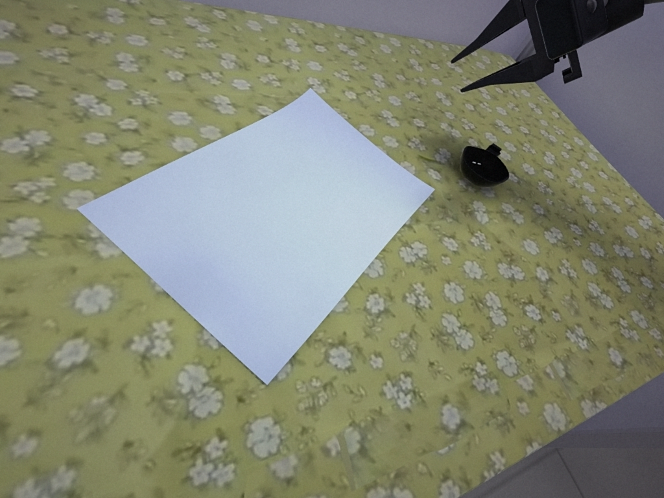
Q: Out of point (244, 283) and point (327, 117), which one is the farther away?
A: point (327, 117)
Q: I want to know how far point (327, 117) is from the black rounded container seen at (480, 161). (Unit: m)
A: 0.229
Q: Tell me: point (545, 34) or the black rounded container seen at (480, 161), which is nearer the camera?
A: point (545, 34)
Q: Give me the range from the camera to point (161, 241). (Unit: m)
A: 0.261
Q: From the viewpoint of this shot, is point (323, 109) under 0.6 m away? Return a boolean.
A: True
